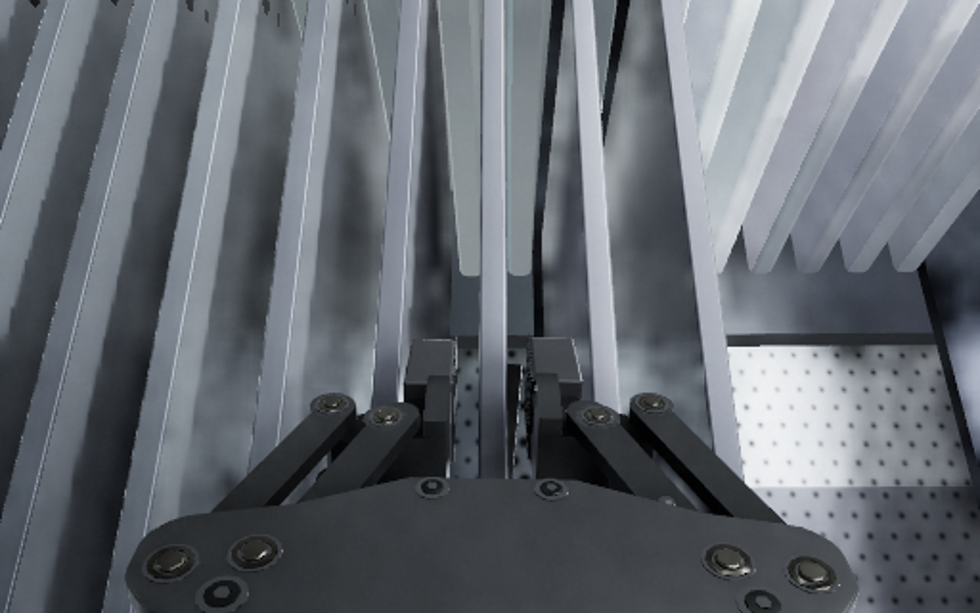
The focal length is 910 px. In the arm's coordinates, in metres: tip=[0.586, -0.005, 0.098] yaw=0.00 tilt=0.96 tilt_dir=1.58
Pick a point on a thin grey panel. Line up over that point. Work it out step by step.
Thin grey panel: pixel (496, 295)
Spot straight below the gripper: (491, 368)
Error right in the image ~ 0.001 m
Error up in the image ~ 0.017 m
Image right, in the arm's axes = (cos(yaw), sin(yaw)) = (cos(0.00), sin(0.00)) = (1.000, 0.000)
Image up, in the arm's axes = (-sin(yaw), cos(yaw)) = (0.000, 1.000)
Move = error right * image right + error up * image up = 0.001 * (1.000, 0.000) + 0.017 * (0.000, 1.000) = (0.001, 0.017) m
New position = tip + move = (0.586, -0.005) + (0.001, 0.017) = (0.587, 0.012) m
Length of the move = sqrt(0.001**2 + 0.017**2) = 0.017 m
Already lined up (within 0.02 m)? 0.017 < 0.02, so yes
